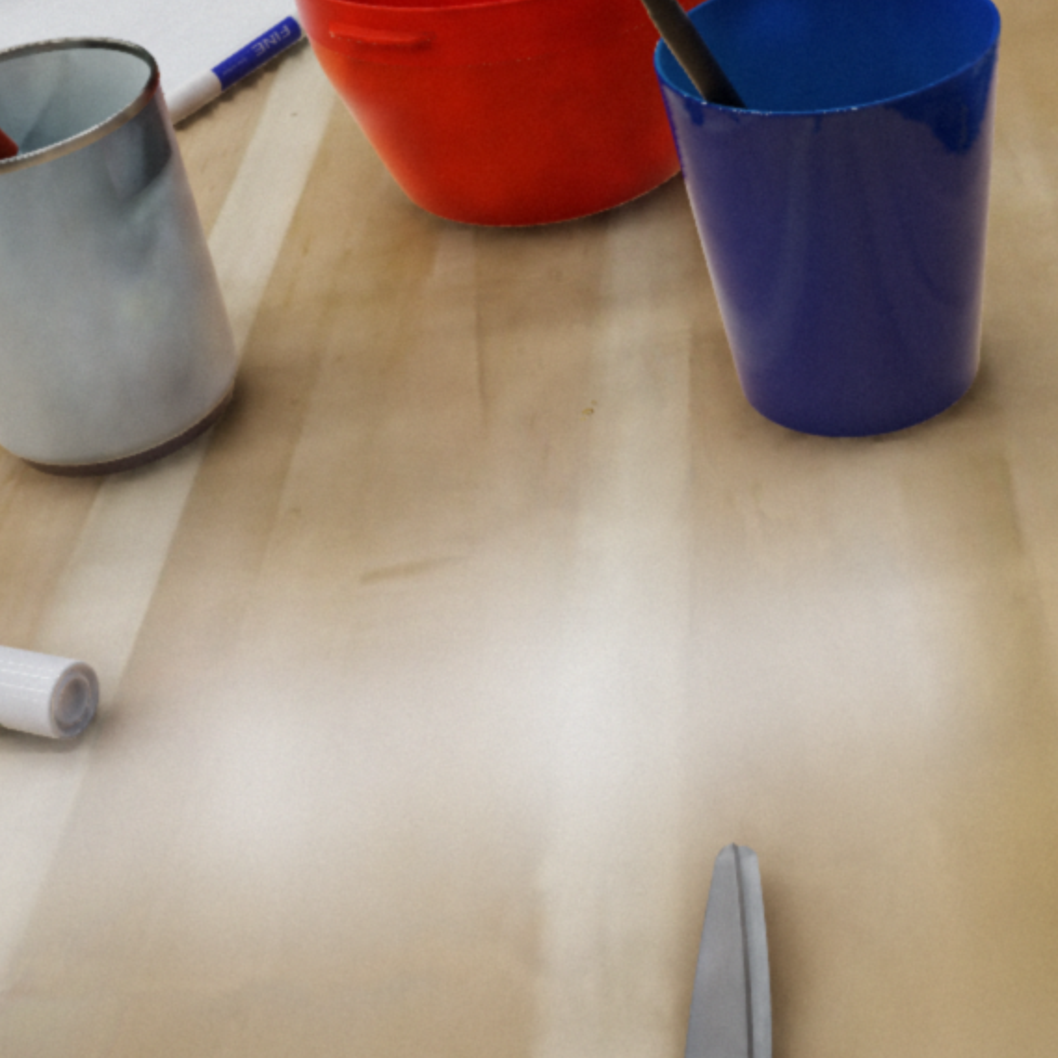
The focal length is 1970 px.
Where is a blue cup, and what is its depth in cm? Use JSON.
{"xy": [841, 298], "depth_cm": 46.2}
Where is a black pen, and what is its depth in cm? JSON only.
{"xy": [701, 60], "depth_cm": 43.1}
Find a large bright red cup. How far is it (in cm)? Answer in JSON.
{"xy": [512, 64], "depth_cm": 55.4}
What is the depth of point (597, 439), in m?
0.508
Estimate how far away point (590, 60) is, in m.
0.558
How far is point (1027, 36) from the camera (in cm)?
66.7
